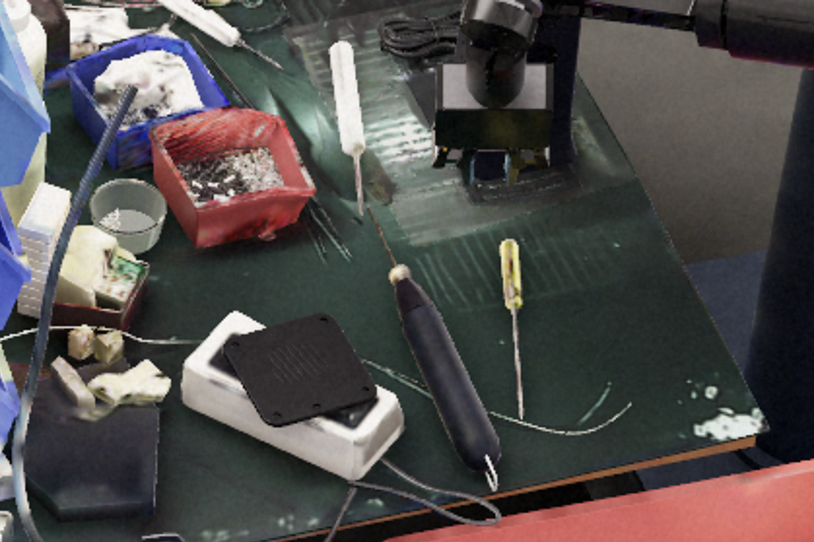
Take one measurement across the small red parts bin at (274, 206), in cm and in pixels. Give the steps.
Real size ≈ 12.0 cm
Opposite edges: (213, 108), (250, 236)
Size in the image = √((250 − 213)² + (236 − 108)²) = 133 px
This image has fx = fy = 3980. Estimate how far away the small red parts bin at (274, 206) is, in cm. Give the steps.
Depth = focal length × real size / size in the image = 3980 × 12.0 / 133 = 359.1 cm
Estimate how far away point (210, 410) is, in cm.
325.7
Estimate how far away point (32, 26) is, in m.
3.348
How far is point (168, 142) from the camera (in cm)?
342.0
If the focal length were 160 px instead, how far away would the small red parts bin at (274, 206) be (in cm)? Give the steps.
Depth = focal length × real size / size in the image = 160 × 12.0 / 133 = 14.4 cm
